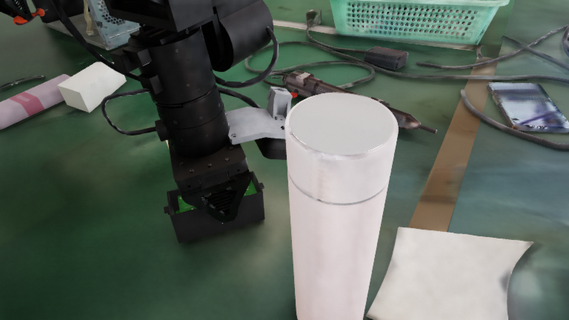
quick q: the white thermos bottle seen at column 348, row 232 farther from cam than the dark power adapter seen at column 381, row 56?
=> no
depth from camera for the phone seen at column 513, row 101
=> around 55.7 cm
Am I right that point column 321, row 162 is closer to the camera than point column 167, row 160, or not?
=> yes
